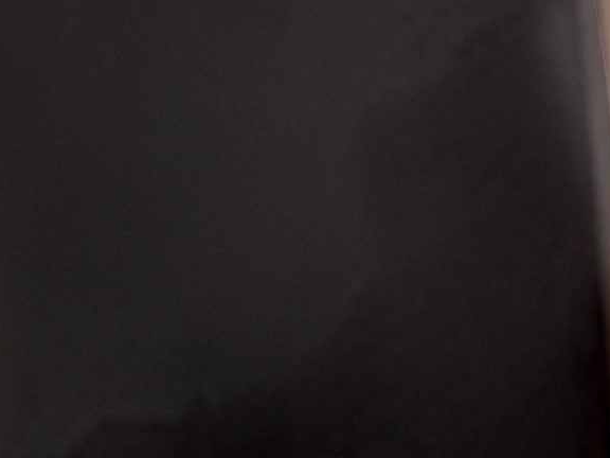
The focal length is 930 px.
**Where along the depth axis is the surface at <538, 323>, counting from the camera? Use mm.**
approximately 90 mm

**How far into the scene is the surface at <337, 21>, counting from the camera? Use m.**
approximately 0.096 m

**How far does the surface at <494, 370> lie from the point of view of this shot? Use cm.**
approximately 8.9 cm

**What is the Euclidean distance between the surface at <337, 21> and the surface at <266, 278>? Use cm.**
approximately 2.8 cm

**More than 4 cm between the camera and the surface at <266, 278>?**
yes

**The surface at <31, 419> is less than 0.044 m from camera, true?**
no

